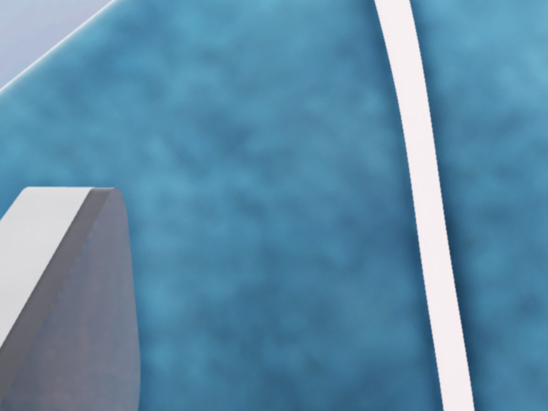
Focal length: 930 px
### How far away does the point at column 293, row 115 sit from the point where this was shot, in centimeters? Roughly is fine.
Approx. 10cm

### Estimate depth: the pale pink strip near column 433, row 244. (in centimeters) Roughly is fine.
Approx. 9cm

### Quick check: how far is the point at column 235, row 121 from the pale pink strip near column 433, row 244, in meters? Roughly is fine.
Approx. 0.03m

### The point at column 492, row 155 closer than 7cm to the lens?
Nope

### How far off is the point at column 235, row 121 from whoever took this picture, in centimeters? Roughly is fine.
Approx. 10cm

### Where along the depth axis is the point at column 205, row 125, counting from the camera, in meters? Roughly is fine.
Approx. 0.11m

